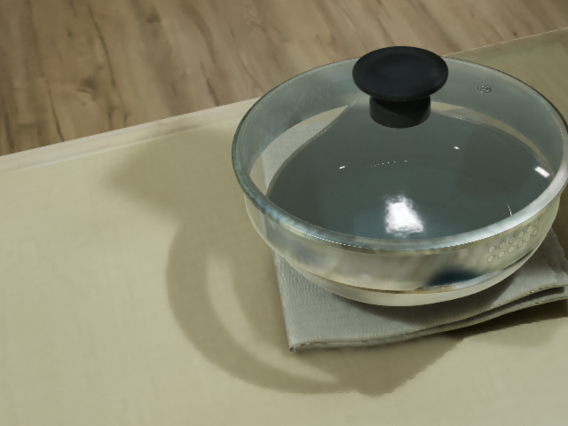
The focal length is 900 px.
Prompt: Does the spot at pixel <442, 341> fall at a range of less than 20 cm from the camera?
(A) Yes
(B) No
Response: (B) No

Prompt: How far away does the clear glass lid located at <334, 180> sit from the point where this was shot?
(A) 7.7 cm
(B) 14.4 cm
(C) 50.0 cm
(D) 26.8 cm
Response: (C) 50.0 cm

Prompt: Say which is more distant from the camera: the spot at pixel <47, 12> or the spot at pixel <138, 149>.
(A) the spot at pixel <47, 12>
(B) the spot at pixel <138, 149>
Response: (A) the spot at pixel <47, 12>

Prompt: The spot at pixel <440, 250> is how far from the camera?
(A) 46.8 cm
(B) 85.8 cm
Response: (A) 46.8 cm

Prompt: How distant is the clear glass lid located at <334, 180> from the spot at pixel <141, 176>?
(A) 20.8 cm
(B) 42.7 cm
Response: (A) 20.8 cm

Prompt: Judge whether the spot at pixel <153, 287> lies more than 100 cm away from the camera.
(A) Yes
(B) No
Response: (B) No

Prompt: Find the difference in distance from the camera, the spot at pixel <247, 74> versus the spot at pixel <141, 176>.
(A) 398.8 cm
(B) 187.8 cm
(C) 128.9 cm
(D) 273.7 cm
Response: (C) 128.9 cm

